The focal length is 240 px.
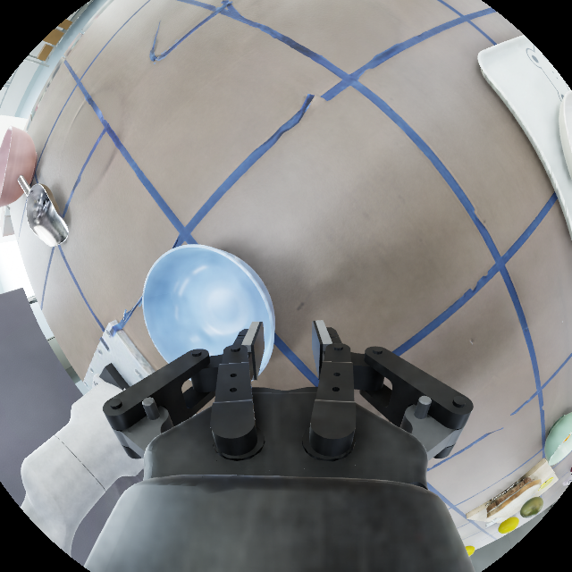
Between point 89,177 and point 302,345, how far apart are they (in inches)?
15.47

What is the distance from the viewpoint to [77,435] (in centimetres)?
18.6

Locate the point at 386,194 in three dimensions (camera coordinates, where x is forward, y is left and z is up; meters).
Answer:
(0.191, -0.090, 0.082)

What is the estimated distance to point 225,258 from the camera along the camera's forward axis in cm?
21.2

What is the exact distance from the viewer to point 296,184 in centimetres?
20.5

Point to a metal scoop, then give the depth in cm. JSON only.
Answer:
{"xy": [46, 230], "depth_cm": 28.1}

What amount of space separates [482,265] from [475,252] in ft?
0.056

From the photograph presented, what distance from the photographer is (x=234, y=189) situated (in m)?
0.217

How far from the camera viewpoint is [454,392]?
6.6 cm

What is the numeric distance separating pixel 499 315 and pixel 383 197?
185mm

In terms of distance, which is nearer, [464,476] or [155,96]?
[155,96]

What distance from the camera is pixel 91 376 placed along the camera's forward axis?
0.335m

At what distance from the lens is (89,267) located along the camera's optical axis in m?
0.287

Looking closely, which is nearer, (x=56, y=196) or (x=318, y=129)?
(x=318, y=129)

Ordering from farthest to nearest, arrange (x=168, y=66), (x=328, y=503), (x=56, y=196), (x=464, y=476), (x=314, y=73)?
(x=56, y=196), (x=464, y=476), (x=168, y=66), (x=314, y=73), (x=328, y=503)

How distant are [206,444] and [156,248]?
0.823ft

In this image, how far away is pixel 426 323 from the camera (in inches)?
8.20

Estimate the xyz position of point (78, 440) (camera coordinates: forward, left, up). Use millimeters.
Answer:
(181, 275, -204)
